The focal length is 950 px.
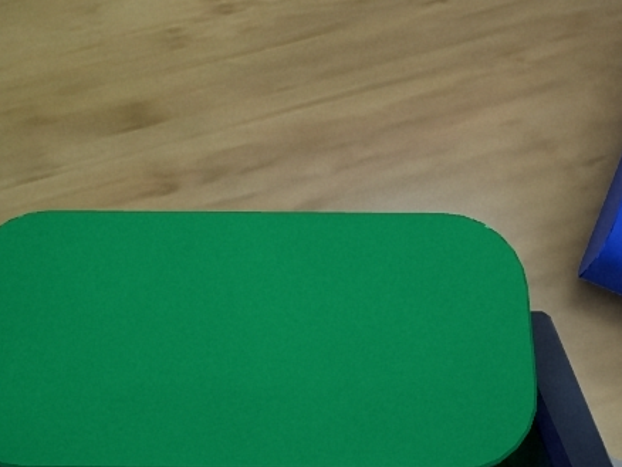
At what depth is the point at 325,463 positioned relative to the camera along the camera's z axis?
0.09 metres

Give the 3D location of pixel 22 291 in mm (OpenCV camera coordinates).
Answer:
(-30, 6, 99)

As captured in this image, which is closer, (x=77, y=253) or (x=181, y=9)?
(x=77, y=253)

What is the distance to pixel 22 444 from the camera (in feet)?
0.30

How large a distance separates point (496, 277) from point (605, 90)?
217mm

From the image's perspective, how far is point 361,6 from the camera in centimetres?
30.9

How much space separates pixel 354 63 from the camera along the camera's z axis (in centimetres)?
30.0

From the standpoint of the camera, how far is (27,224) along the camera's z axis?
0.333 feet

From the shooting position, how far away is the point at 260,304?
0.325ft

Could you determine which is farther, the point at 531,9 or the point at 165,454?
the point at 531,9

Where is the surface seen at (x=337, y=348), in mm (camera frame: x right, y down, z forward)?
(3, 12, 97)

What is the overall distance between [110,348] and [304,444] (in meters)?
0.02

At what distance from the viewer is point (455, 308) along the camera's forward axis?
100 millimetres

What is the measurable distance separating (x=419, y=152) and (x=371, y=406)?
0.656 ft

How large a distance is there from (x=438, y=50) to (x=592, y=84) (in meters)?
0.05

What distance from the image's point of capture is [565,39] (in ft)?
1.01

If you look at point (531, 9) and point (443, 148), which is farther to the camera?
point (531, 9)

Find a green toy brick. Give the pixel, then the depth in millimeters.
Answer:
(333,418), 95 millimeters
